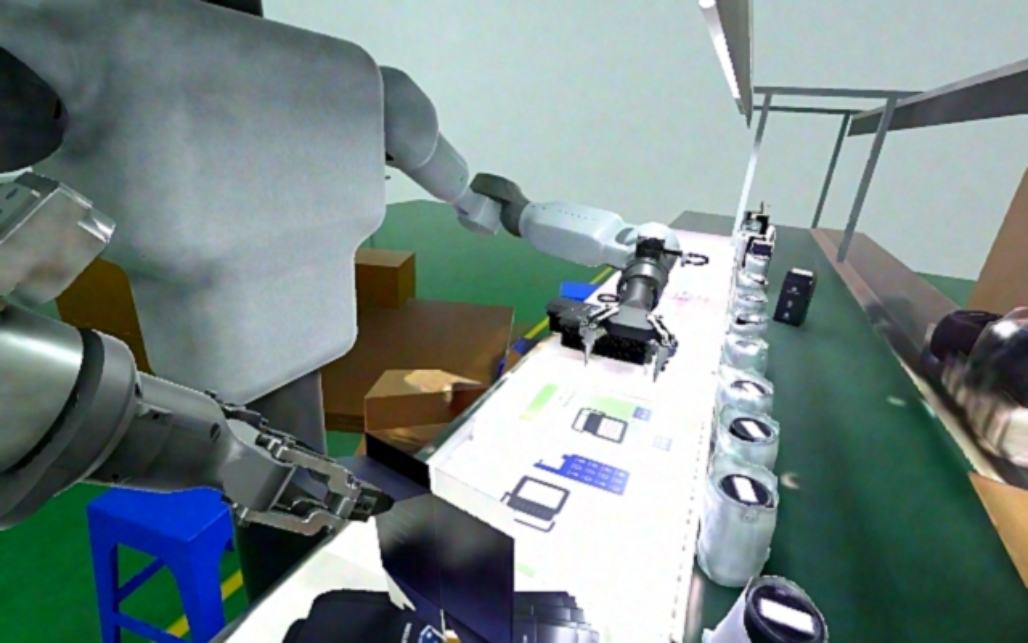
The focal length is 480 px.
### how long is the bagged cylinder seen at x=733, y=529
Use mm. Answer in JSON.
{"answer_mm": 153}

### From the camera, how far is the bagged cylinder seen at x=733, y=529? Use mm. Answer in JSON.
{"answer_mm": 574}

